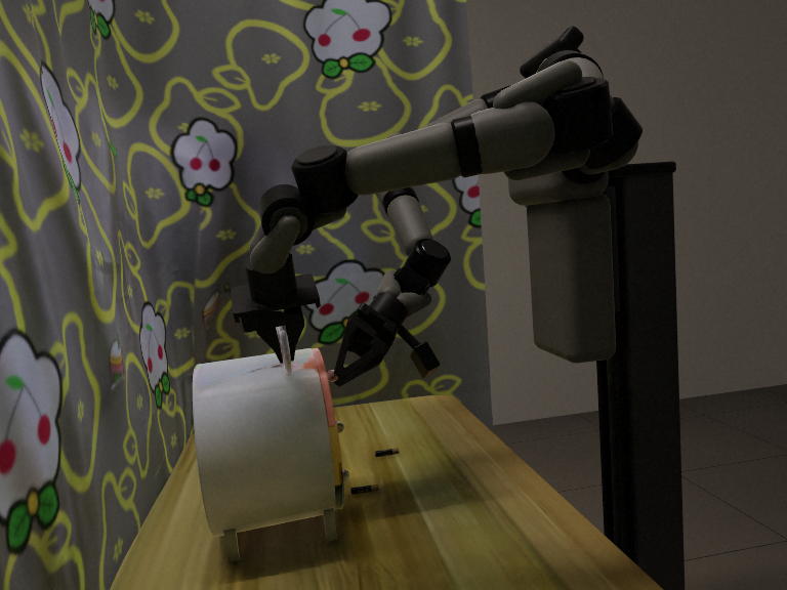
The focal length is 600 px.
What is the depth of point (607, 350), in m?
1.035
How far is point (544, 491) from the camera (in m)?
0.914
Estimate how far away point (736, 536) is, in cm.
209.8
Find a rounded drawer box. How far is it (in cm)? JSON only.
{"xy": [258, 433], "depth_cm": 74.5}
